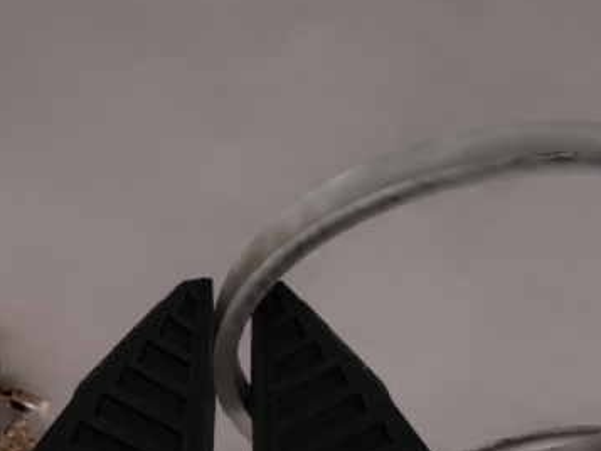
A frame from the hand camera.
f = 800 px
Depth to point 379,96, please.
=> ~16 centimeters
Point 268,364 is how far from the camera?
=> ~11 centimeters
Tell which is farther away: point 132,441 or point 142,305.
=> point 142,305
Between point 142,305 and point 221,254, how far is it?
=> ~3 centimeters
